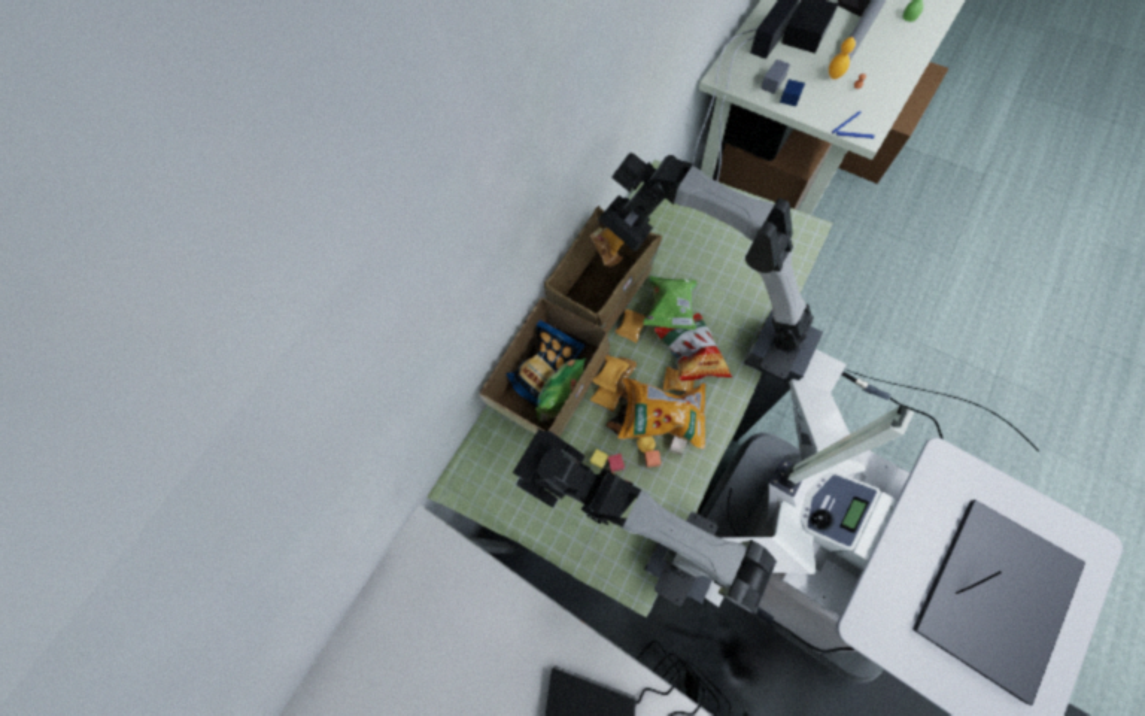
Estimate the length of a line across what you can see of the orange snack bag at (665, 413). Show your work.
True size ≈ 20.6 cm
Edge pixels: (626, 410), (704, 416)
Size in pixels = √((704 − 626)² + (416 − 410)²) = 78 px
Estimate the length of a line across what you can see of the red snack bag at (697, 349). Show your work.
True size ≈ 11.7 cm
Edge pixels: (675, 361), (714, 342)
Size in pixels = √((714 − 675)² + (361 − 342)²) = 43 px
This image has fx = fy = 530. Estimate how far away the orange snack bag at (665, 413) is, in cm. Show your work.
Distance = focal length × true size ÷ size in pixels = 530 × 20.6 ÷ 78 = 140.0 cm
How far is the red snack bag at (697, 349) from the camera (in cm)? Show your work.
Distance = focal length × true size ÷ size in pixels = 530 × 11.7 ÷ 43 = 144.2 cm
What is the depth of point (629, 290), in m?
1.45
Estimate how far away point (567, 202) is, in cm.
129.6
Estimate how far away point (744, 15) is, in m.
1.96
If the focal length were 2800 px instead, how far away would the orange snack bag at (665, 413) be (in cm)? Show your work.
Distance = focal length × true size ÷ size in pixels = 2800 × 20.6 ÷ 78 = 739.5 cm
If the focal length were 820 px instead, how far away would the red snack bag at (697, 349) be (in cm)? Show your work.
Distance = focal length × true size ÷ size in pixels = 820 × 11.7 ÷ 43 = 223.1 cm
